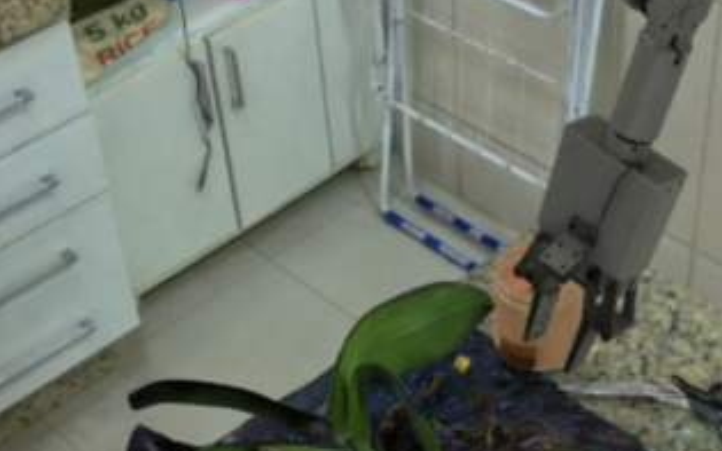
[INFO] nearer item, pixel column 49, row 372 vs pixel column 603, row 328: Pixel column 603, row 328.
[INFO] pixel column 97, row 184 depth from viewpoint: 2.5 metres.
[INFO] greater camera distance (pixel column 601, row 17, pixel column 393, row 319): Pixel column 601, row 17.
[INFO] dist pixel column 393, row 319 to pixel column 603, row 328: 0.2 metres.
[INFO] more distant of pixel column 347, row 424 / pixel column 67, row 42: Pixel column 67, row 42.
